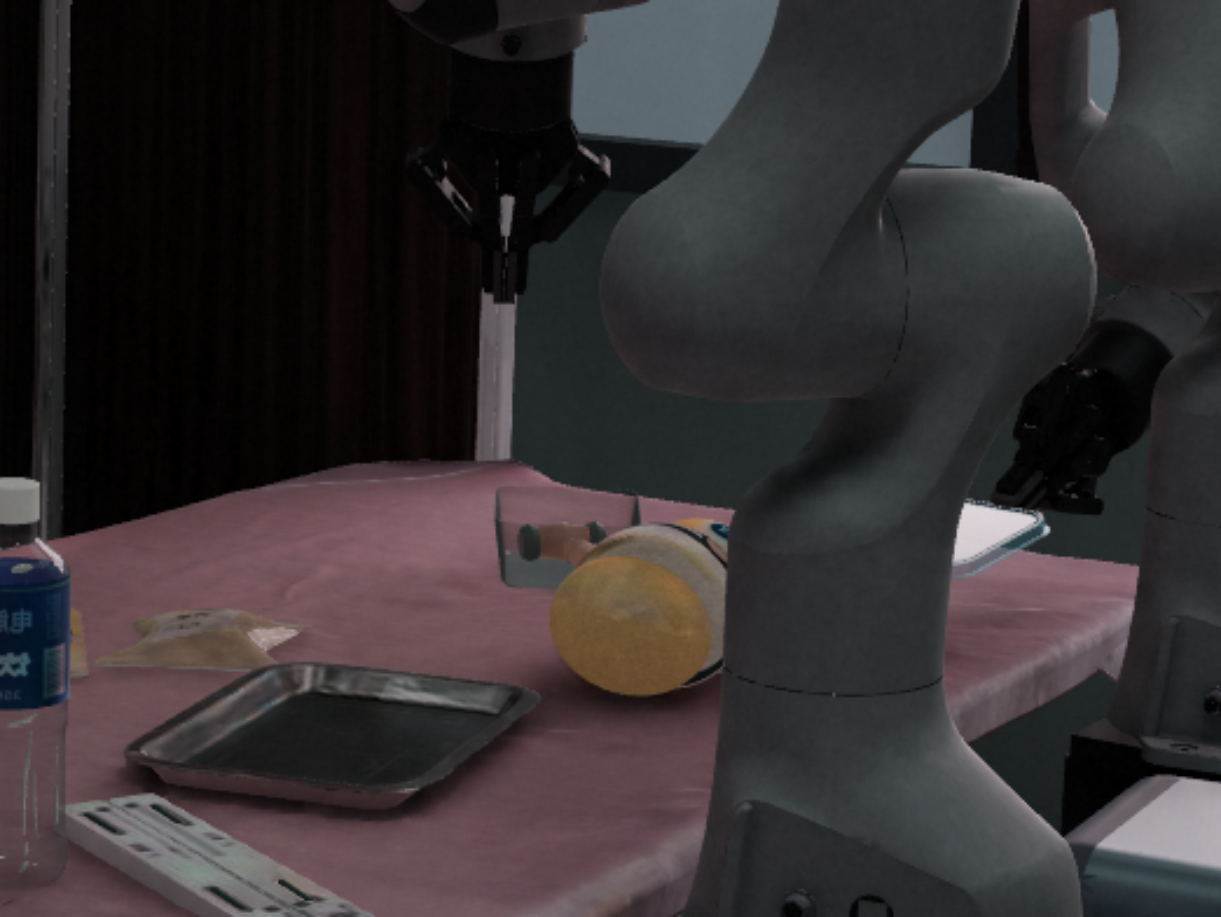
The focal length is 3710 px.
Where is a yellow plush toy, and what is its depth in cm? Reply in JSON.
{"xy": [670, 611], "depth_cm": 232.9}
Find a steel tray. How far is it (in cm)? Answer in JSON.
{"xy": [330, 724], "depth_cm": 226.2}
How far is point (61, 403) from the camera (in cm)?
305.1
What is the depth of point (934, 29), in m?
1.701
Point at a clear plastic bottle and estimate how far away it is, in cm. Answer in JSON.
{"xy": [15, 632], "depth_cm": 189.2}
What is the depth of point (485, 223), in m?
2.261
